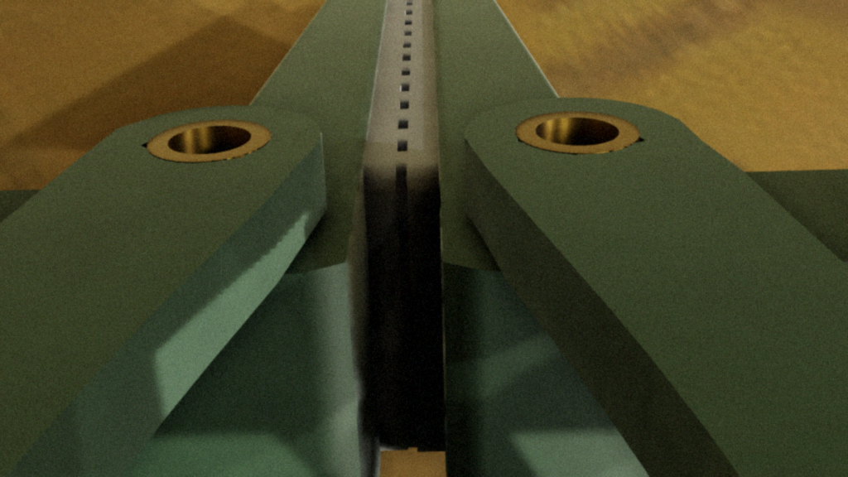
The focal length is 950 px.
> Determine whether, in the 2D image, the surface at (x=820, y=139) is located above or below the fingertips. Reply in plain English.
The surface at (x=820, y=139) appears below the fingertips in the 2D image.
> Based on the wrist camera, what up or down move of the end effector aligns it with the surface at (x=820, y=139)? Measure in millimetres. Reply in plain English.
Shift 17 mm down to line up.
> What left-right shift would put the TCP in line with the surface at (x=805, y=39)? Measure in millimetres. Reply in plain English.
Approximately 64 mm to the right.
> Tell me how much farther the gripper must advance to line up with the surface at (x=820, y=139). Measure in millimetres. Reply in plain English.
15 mm or so.
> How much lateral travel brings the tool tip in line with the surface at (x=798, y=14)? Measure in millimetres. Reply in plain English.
Should be 64 mm to the right.
